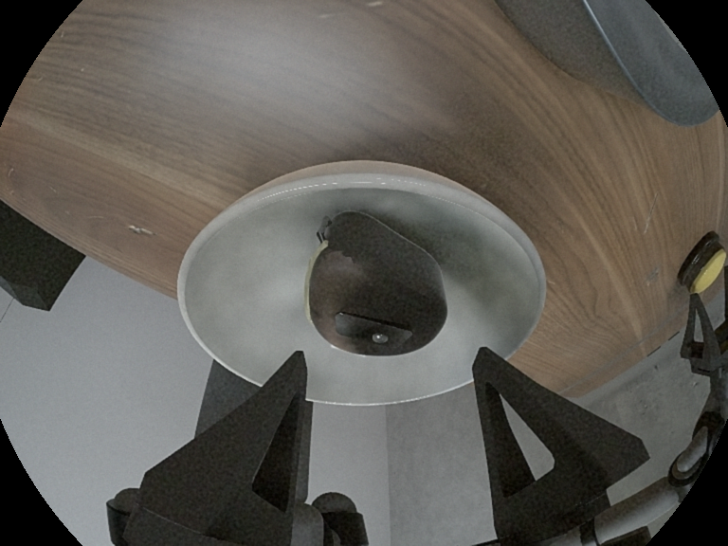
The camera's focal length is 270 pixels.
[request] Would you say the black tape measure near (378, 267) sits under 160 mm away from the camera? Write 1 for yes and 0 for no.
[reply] 1
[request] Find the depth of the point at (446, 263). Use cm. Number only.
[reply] 13.1
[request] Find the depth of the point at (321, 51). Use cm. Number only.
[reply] 7.6
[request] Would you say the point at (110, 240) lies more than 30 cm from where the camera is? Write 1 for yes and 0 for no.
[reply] 0
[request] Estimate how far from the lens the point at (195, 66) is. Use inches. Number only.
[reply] 2.8
